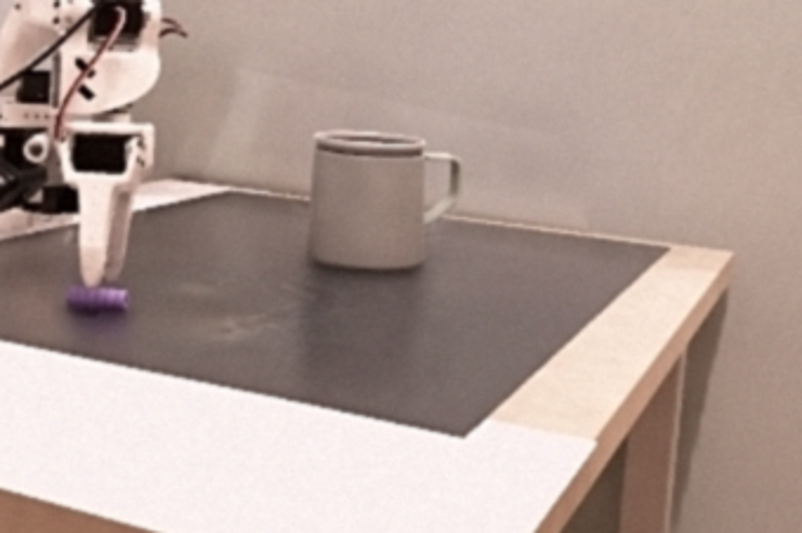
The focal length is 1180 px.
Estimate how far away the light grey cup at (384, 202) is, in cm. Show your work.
Physical size ≈ 11.3 cm
Edge pixels: (309, 197), (451, 207)
Size in pixels = √((451 − 309)² + (207 − 197)²) = 142 px
Distance from the camera = focal length × physical size / size in pixels = 1180 × 11.3 / 142 = 93.9 cm
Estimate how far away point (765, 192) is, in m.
1.06
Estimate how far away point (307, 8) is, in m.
1.24
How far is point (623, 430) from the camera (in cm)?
62.9
